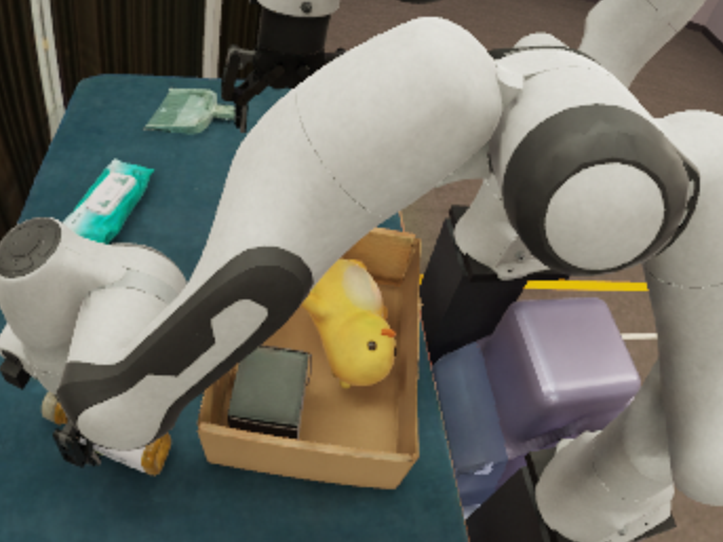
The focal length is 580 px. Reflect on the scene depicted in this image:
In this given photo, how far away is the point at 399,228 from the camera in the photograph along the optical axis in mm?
1050

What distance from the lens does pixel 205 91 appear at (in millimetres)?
1192

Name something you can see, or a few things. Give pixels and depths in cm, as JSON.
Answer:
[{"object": "yellow plush duck", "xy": [350, 308], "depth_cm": 79.7}, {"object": "light green dustpan", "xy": [178, 106], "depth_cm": 116.2}]

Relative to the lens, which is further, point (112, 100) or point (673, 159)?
point (112, 100)

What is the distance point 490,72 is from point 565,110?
6.0cm

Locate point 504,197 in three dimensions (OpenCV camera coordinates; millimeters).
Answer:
(81, -42, 319)

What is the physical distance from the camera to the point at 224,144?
1120 millimetres

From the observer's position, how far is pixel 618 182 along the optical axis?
26.7cm

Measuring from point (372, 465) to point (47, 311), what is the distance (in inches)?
15.90

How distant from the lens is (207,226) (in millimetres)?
978

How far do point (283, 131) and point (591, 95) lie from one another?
0.185 meters

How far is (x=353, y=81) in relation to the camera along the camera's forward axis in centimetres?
32.6

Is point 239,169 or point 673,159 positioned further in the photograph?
point 239,169

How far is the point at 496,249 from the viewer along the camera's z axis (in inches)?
38.26

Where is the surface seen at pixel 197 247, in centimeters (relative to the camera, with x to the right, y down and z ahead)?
(-27.7, -3.6, 94.6)

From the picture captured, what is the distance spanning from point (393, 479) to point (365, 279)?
0.920ft

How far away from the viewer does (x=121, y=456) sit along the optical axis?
0.660 m
